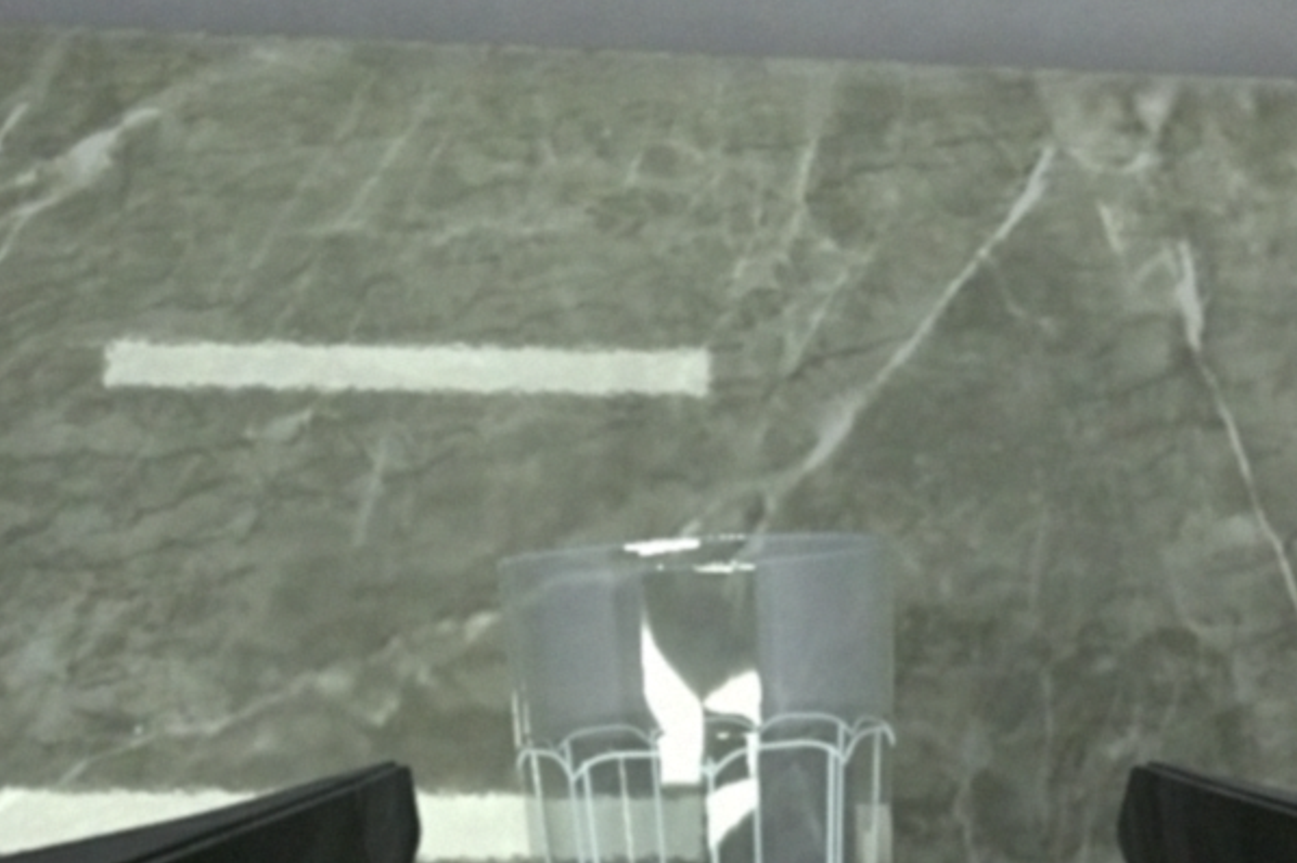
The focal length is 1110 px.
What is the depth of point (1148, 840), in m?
0.12
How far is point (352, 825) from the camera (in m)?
0.10
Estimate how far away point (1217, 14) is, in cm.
31.0
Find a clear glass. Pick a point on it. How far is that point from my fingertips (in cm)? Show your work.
Where the fingertips would meet: pixel (764, 740), depth ≈ 11.9 cm
Clear glass: pixel (773, 645), depth ≈ 19.4 cm
Ahead = object depth - fingertip depth = 19.4 - 11.9 = 7.5 cm
Right of the fingertips ≈ 0.5 cm
Down from the fingertips ≈ 1.0 cm
Distance = √(ahead² + right² + down²) = √(7.5² + 0.5² + 1.0²) = 7.6 cm
